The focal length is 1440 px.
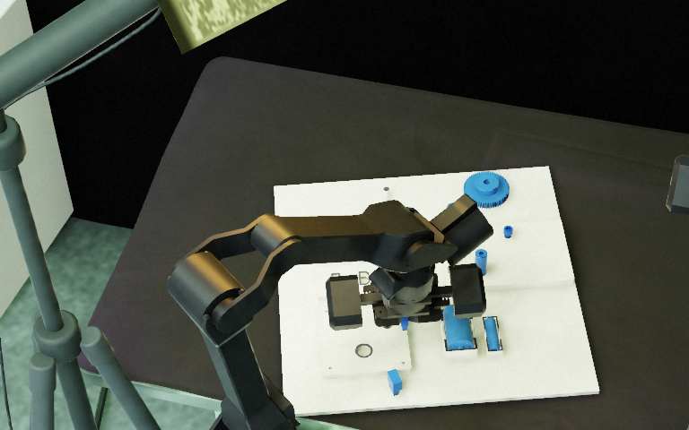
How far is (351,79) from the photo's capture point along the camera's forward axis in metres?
2.154

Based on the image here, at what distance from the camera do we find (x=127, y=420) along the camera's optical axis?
268.1 centimetres

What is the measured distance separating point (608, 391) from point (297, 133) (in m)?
0.607

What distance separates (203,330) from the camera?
4.532 ft

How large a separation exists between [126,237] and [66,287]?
0.169 meters

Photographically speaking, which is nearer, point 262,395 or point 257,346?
point 262,395

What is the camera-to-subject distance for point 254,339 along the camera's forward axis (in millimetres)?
1828

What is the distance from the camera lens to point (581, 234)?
192.9 cm

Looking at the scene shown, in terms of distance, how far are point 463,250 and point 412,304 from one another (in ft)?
0.297

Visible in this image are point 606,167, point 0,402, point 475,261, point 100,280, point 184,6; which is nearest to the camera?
point 184,6

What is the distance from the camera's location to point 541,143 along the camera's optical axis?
204.7 cm

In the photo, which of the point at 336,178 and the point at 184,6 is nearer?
the point at 184,6

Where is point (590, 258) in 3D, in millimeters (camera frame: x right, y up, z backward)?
(325, -58, -1900)

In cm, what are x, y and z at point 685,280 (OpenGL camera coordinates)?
(44.4, -8.6, -186.8)

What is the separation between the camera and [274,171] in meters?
2.029

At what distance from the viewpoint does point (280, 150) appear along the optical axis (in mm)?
2056

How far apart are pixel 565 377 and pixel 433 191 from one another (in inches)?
13.88
